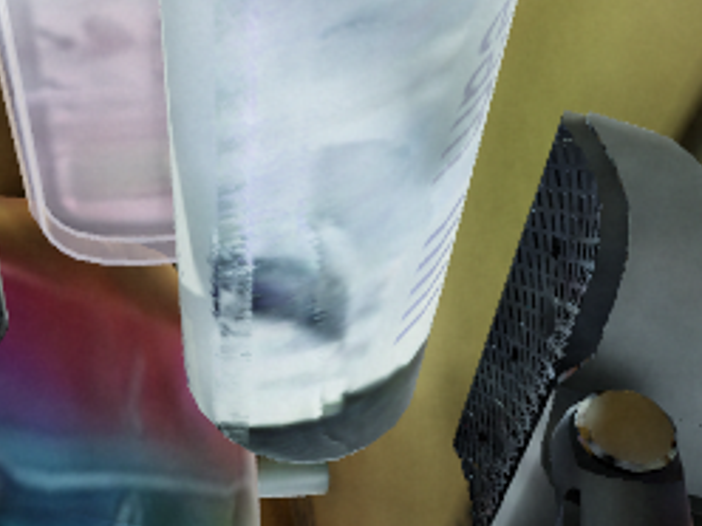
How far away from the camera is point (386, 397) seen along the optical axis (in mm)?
199

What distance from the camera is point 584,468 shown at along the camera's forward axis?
7.8 cm

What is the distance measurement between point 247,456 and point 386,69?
0.442ft

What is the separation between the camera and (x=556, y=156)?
10.0 centimetres

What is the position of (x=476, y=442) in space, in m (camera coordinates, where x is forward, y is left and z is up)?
(0.131, -0.017, -0.024)

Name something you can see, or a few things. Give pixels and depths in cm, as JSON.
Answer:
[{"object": "tall white tube", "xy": [324, 83], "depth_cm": 13.2}]

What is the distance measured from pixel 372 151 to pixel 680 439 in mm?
66

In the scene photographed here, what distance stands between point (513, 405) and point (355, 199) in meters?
0.046

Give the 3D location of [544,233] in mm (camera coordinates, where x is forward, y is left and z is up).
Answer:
(104, -20, 3)

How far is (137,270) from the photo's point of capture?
244 millimetres

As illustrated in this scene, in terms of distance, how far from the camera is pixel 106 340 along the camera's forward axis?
21.2 cm

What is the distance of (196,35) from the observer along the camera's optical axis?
5.33 inches

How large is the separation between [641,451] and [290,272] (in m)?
0.090

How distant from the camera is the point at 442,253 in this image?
6.94 inches

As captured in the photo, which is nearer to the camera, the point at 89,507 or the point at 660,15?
the point at 660,15

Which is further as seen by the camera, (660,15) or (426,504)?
(426,504)

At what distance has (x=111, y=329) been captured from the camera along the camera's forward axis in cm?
21.5
